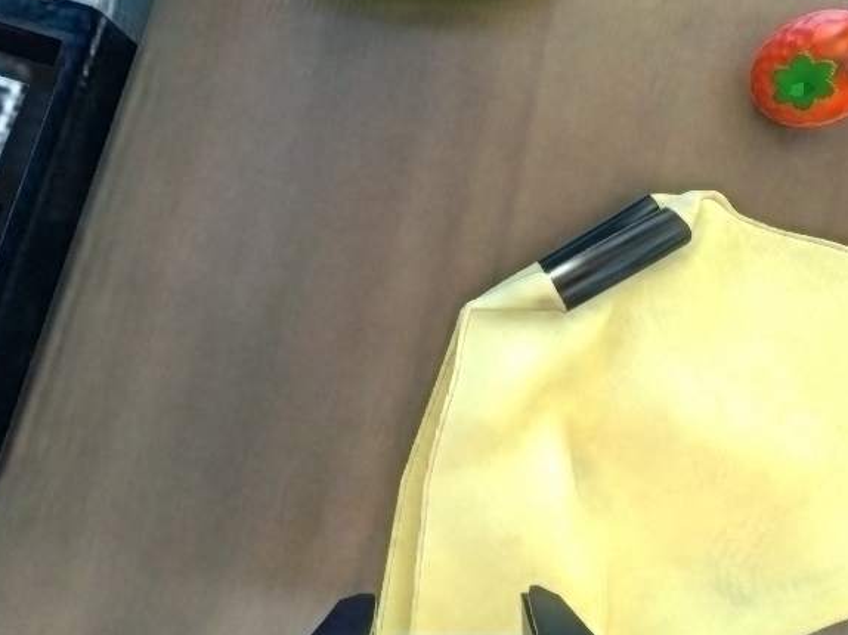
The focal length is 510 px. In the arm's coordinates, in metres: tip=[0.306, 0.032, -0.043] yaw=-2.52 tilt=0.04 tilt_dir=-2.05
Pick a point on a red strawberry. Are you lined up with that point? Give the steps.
Red strawberry: pixel (826, 45)
Going straight down, the gripper lands at: (443, 586)
Gap right in the image ≈ 0.126 m
Gap up in the image ≈ 0.181 m
Image right, in the arm's axes = (cos(yaw), sin(yaw)) = (cos(-2.52), sin(-2.52)) = (-0.813, -0.582)
Image up, in the arm's axes = (-sin(yaw), cos(yaw)) = (0.582, -0.813)
Move = gap right * image right + gap up * image up = 0.126 * (-0.813, -0.582) + 0.181 * (0.582, -0.813) = (0.003, -0.220) m
Goal = tip + move = (0.306, 0.032) + (0.003, -0.220) = (0.309, -0.188) m
Length of the move = sqrt(0.003^2 + (-0.220)^2) = 0.220 m
Lined up (within 0.02 m)? 0.220 >= 0.02, so no
